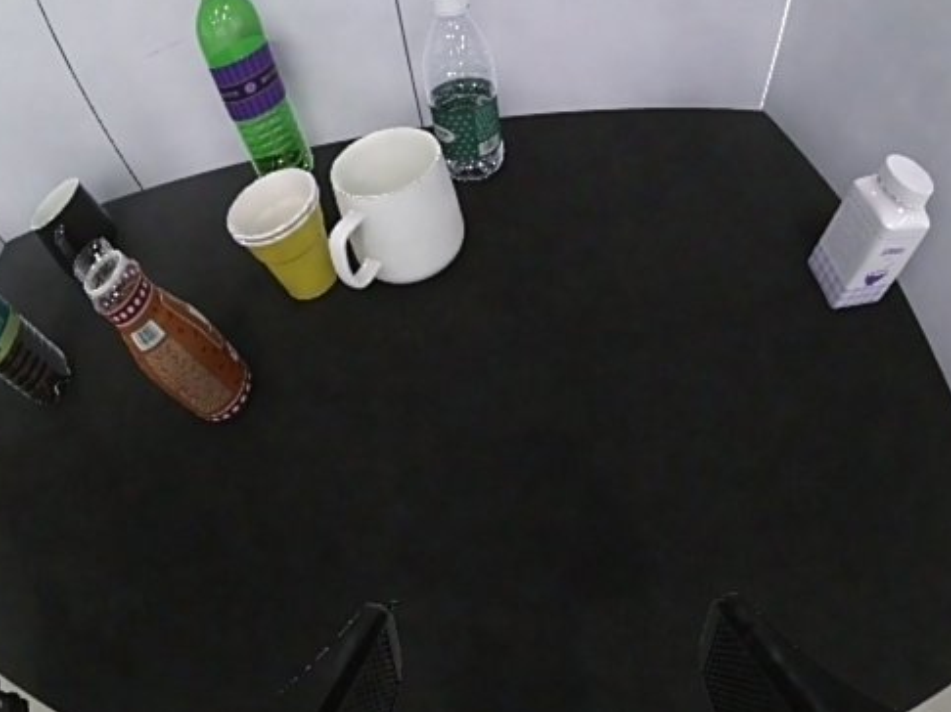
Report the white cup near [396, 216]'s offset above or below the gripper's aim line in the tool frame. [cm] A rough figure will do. Up by 10 cm.
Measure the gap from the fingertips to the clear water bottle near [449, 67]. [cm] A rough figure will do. 37 cm.
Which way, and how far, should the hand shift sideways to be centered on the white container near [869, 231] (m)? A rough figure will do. Right by 0.23 m.
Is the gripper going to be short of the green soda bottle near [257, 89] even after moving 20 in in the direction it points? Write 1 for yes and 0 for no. 0
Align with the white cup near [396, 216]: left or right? Left.
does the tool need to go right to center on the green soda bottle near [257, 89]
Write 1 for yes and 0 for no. 0
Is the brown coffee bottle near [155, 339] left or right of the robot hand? Left.
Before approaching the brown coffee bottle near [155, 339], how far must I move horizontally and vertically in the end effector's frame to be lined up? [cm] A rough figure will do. Left by 23 cm / up by 3 cm.
